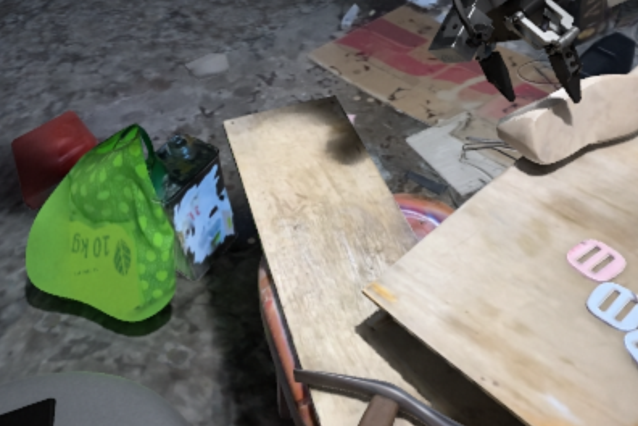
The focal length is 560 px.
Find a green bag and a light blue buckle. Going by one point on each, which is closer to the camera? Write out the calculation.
Green bag: at (79, 241), depth ≈ 115.3 cm
Light blue buckle: at (595, 300), depth ≈ 47.5 cm
Comparison: 47.5 < 115.3
Closer to the camera: light blue buckle
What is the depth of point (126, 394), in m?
0.793
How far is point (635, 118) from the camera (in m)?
0.600
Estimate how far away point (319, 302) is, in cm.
59.0
